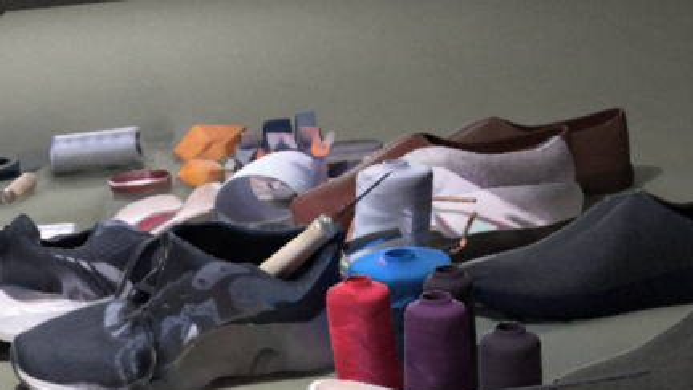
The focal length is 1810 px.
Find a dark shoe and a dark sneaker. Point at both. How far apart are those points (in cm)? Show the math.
Dark shoe: at (597, 262), depth ≈ 135.2 cm
Dark sneaker: at (186, 344), depth ≈ 126.4 cm
Difference across the image ≈ 30.1 cm
Depth difference = 135.2 - 126.4 = 8.8 cm
Distance = √(difference across the image² + depth difference²) = √(30.1² + 8.8²) = 31.4 cm
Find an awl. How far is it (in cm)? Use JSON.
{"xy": [287, 254], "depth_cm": 128.3}
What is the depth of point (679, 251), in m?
1.371
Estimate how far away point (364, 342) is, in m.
1.185
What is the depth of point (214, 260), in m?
1.260
